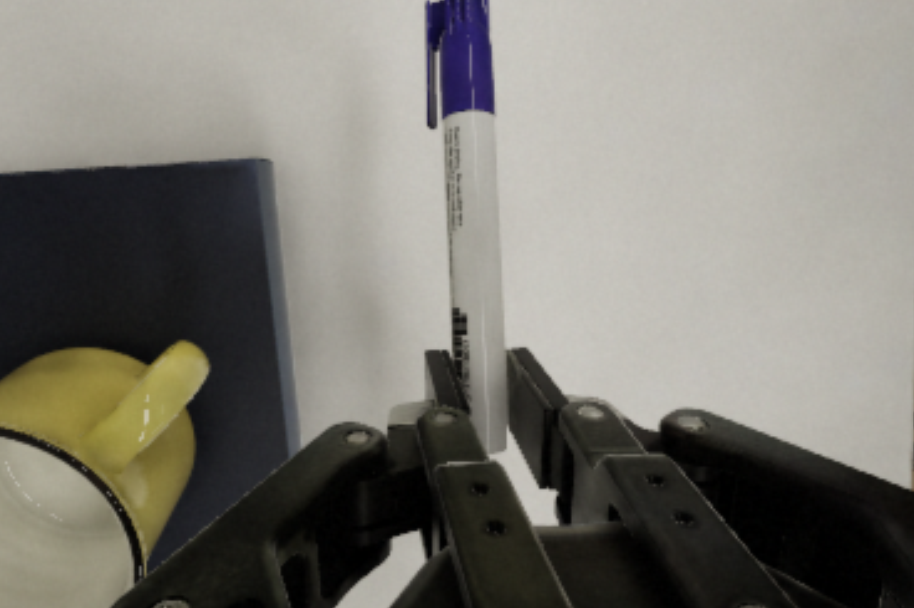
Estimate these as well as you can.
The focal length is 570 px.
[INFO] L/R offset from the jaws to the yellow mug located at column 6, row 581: left: 169 millimeters
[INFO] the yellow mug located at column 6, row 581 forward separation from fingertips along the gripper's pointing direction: 33 millimeters
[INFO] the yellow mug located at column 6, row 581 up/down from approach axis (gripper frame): down: 96 millimeters
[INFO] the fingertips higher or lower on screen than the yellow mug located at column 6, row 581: higher
